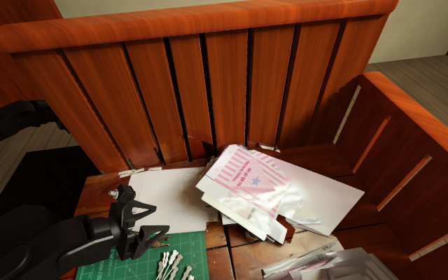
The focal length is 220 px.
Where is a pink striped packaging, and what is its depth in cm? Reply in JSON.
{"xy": [243, 180], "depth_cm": 61.8}
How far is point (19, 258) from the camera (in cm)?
34.2
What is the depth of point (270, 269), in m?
0.479
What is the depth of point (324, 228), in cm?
54.5
